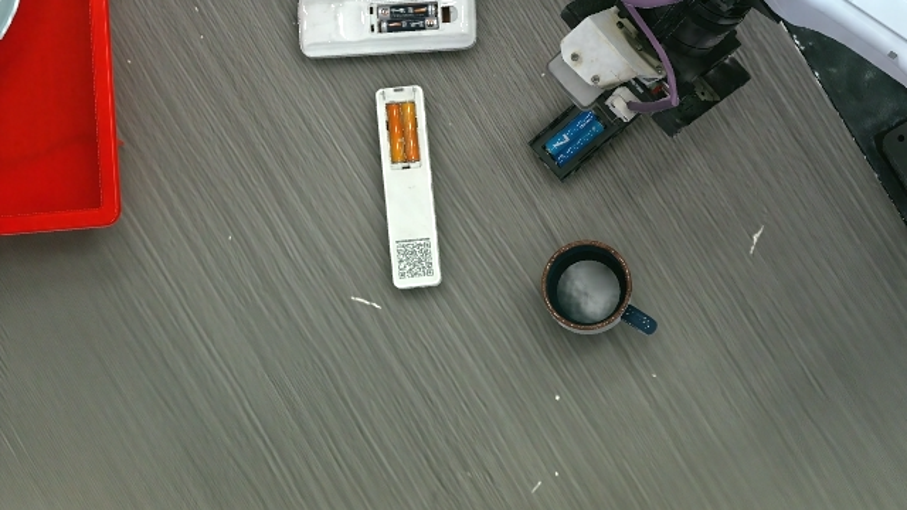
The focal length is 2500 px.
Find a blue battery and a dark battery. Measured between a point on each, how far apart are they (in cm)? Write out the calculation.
Blue battery: at (559, 159), depth ≈ 185.5 cm
Dark battery: at (417, 23), depth ≈ 186.2 cm
Difference across the image ≈ 14.6 cm
Depth difference = 186.2 - 185.5 = 0.7 cm
Straight-line distance = √(difference across the image² + depth difference²) = √(14.6² + 0.7²) = 14.6 cm
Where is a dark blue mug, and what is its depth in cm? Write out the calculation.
Pixel: (569, 286)
Edge pixels: (554, 318), (630, 278)
Span in the image = √((630 - 554)² + (318 - 278)²) = 86 px
True span ≈ 6.1 cm
Depth = focal length · true span / span in the image = 2500 · 6.1 / 86 = 177.3 cm
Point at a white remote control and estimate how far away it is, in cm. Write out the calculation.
Pixel: (404, 227)
Edge pixels: (398, 86), (418, 287)
Span in the image = √((418 - 398)² + (287 - 86)²) = 202 px
True span ≈ 15.0 cm
Depth = focal length · true span / span in the image = 2500 · 15.0 / 202 = 185.6 cm
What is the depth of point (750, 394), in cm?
184.6
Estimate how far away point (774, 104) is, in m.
1.861
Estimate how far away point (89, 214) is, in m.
1.809
